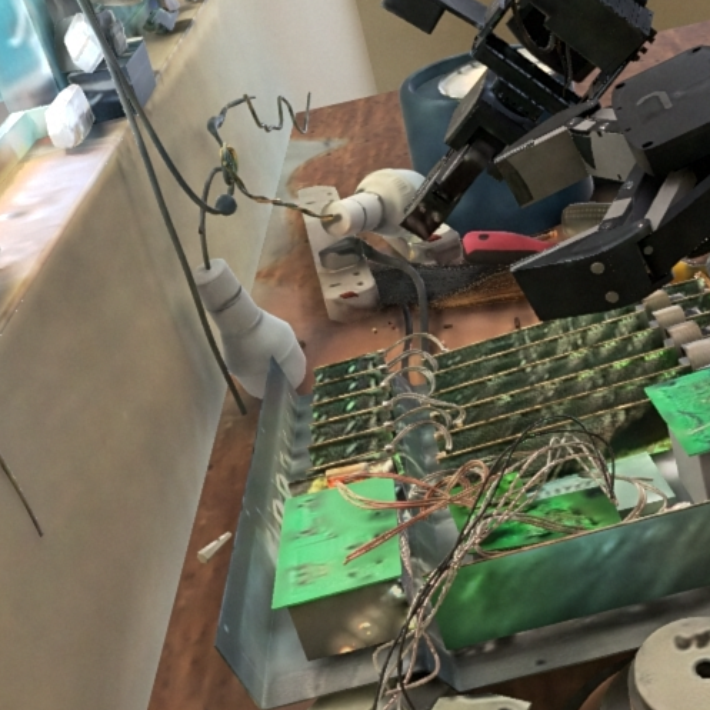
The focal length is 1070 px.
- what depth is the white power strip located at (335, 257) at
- 100.1 centimeters
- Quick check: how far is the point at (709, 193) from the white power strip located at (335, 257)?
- 62.1 centimeters
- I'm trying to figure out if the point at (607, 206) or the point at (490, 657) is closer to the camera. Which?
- the point at (490, 657)
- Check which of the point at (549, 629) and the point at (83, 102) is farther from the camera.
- the point at (83, 102)
